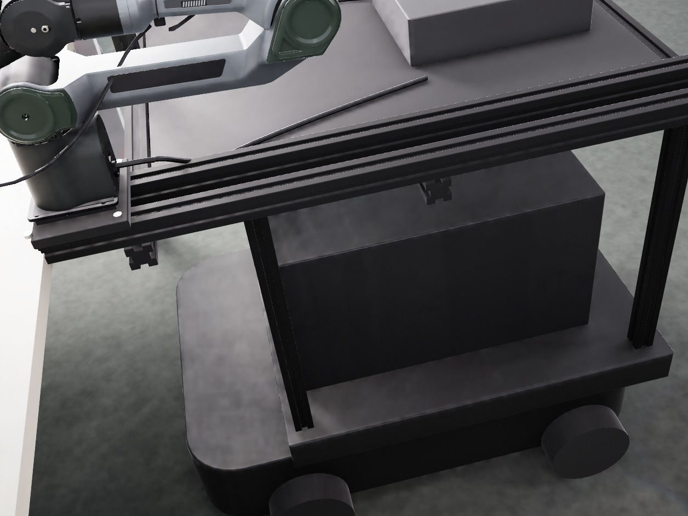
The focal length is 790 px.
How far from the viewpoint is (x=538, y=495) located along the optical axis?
139.7 centimetres

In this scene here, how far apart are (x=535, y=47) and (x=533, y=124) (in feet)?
0.763

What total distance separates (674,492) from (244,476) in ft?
2.429

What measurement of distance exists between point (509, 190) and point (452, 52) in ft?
0.781

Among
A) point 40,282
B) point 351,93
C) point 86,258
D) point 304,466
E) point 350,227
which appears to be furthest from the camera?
point 86,258

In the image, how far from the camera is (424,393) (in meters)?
1.281

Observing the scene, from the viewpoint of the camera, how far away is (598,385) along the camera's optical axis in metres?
1.298

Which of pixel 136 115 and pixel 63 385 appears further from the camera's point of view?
pixel 63 385

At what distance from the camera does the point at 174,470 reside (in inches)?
59.90

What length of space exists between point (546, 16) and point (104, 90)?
24.11 inches

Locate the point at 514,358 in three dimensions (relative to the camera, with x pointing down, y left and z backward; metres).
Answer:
(0.167, -0.283, -1.314)

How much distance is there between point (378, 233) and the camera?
1157 mm

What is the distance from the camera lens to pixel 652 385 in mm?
1547

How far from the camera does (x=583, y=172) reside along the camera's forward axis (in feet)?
3.978

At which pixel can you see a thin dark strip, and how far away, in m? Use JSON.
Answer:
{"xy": [377, 96], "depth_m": 1.024}

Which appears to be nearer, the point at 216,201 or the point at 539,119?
the point at 216,201

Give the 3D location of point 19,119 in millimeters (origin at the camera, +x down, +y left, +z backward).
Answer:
(-131, 306, -746)

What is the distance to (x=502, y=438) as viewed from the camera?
1.371 m
